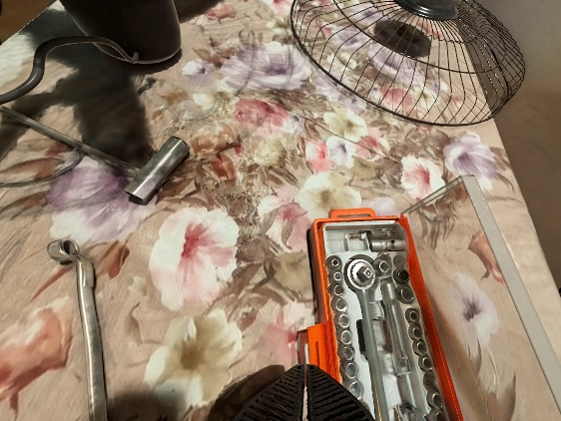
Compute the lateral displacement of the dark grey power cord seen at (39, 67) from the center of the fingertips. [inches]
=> left 8.3 in
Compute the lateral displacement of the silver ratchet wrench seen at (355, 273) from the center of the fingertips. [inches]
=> right 1.9 in
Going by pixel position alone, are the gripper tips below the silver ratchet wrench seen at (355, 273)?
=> yes
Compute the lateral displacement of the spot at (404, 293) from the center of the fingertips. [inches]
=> right 4.0 in
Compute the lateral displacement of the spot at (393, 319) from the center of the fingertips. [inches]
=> right 3.3 in
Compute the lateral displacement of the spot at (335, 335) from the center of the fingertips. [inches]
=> right 1.0 in
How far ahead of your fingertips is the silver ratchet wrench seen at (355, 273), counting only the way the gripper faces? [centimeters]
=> 6.4 cm
